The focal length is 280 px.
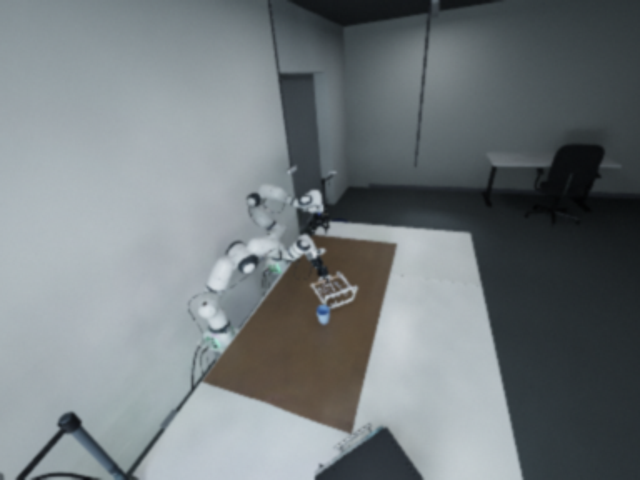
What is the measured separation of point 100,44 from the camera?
1357 mm

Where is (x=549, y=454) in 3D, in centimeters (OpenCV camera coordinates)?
(136.1, 127.5, 165.2)

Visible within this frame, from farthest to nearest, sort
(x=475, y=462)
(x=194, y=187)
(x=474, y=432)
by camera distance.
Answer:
(x=194, y=187) > (x=474, y=432) > (x=475, y=462)

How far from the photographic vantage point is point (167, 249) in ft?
6.047

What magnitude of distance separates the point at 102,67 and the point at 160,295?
1.315 meters

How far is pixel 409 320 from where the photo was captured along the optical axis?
1.656 metres

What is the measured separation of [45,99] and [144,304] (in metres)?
1.147

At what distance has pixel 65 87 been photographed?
49.02 inches

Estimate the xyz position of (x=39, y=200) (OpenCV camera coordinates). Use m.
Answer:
(-1.226, -0.169, 1.199)

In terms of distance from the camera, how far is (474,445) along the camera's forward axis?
1.083 m

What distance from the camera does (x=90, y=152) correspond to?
53.72 inches

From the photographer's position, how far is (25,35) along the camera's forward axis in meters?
1.107

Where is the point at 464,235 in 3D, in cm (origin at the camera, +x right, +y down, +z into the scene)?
(128.7, -3.4, 248.3)

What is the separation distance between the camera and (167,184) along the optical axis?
5.878ft

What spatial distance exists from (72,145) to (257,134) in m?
1.594

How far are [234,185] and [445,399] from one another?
83.84 inches

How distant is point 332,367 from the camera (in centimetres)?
142.5

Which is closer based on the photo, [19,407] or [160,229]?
[19,407]

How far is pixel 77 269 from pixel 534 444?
2.765m

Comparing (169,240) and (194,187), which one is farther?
(194,187)

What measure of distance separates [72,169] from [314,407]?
62.40 inches

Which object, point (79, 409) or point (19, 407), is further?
point (79, 409)

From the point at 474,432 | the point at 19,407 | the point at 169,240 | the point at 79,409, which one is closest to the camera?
the point at 474,432
